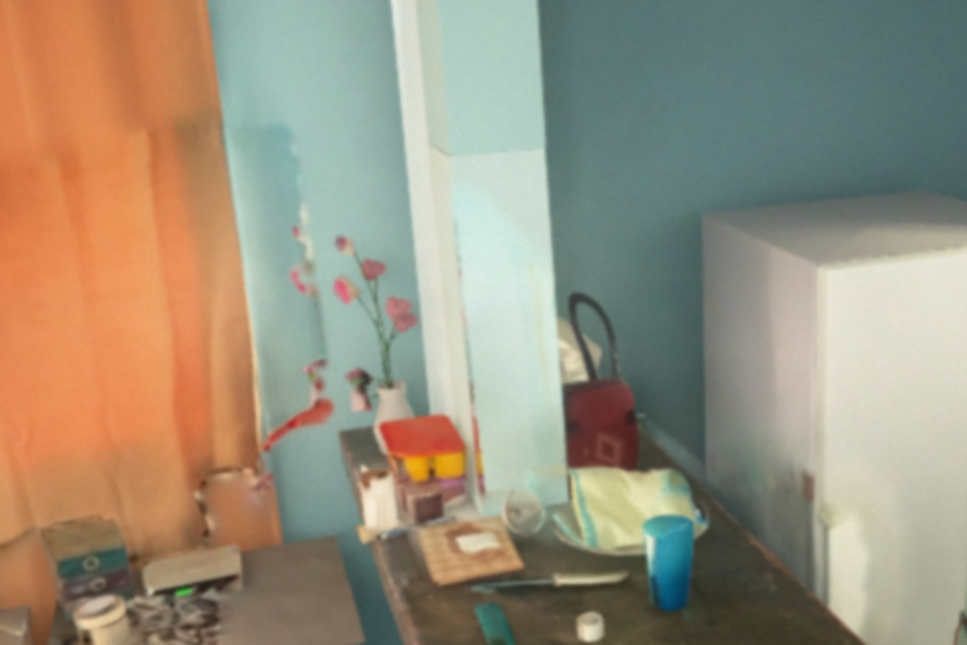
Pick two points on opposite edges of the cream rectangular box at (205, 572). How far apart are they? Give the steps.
True size ≈ 18.1 cm
Edge pixels: (144, 583), (240, 567)
Apparent size = √((240 - 144)² + (583 - 567)²) = 97 px
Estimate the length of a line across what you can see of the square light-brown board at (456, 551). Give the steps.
True size ≈ 15.0 cm
Edge pixels: (426, 557), (513, 541)
Apparent size = √((513 - 426)² + (557 - 541)²) = 88 px
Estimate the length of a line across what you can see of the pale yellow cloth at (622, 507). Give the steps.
True size ≈ 20.8 cm
Edge pixels: (574, 507), (694, 507)
Apparent size = 694 - 574 = 120 px
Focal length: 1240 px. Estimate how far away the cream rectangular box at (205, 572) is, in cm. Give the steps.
Distance from the camera = focal length · true size / apparent size = 1240 · 18.1 / 97 = 231.4 cm
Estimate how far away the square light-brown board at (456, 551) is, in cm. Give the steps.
Distance from the camera = focal length · true size / apparent size = 1240 · 15.0 / 88 = 211.4 cm
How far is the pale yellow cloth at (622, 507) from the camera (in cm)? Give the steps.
Distance from the camera = focal length · true size / apparent size = 1240 · 20.8 / 120 = 214.9 cm
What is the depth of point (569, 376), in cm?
260.6
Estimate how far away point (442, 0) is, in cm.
195.9
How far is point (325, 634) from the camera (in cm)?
228.9
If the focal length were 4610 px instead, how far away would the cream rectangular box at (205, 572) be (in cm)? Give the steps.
Distance from the camera = focal length · true size / apparent size = 4610 · 18.1 / 97 = 860.2 cm
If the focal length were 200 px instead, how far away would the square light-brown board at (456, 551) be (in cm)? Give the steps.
Distance from the camera = focal length · true size / apparent size = 200 · 15.0 / 88 = 34.1 cm
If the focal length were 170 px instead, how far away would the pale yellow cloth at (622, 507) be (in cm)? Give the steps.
Distance from the camera = focal length · true size / apparent size = 170 · 20.8 / 120 = 29.5 cm
